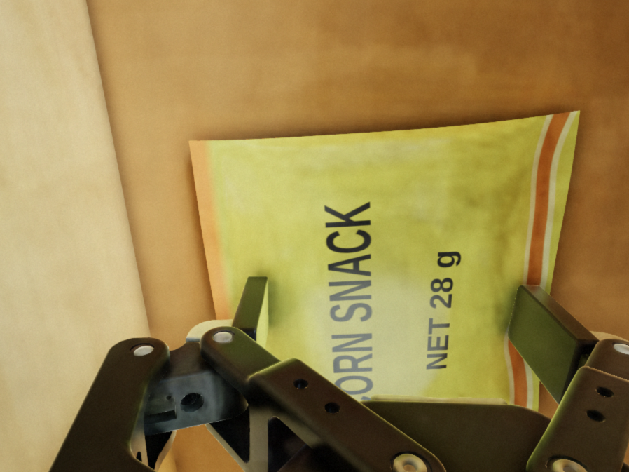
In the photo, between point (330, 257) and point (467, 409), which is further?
point (330, 257)

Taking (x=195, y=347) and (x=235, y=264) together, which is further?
(x=235, y=264)

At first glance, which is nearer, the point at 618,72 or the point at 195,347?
the point at 195,347

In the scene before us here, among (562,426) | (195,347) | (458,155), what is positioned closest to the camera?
(562,426)

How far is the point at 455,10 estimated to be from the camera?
0.141 meters

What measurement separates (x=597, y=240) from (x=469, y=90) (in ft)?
0.237

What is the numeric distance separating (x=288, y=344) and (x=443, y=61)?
10.6 centimetres

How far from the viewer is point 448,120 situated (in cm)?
15.1

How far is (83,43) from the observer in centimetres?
13.7

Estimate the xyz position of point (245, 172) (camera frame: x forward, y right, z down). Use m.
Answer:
(0.145, -0.022, -0.020)

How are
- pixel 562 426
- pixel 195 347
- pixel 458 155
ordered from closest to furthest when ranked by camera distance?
1. pixel 562 426
2. pixel 195 347
3. pixel 458 155

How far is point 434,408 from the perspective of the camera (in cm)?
9.5

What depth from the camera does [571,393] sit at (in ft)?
0.299

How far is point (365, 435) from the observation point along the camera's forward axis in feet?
0.255

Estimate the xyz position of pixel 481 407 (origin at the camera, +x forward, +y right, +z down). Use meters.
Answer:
(0.096, 0.035, 0.036)

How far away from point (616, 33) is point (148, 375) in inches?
6.43

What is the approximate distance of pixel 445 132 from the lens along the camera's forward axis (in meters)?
0.138

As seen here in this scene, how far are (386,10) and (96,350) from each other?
0.444ft

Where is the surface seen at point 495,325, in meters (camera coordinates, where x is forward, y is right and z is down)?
(0.159, 0.063, 0.031)

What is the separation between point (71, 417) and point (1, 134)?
0.246 ft

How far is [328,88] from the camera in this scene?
0.486 ft

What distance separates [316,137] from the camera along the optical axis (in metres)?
0.142

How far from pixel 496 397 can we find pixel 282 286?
3.71 inches
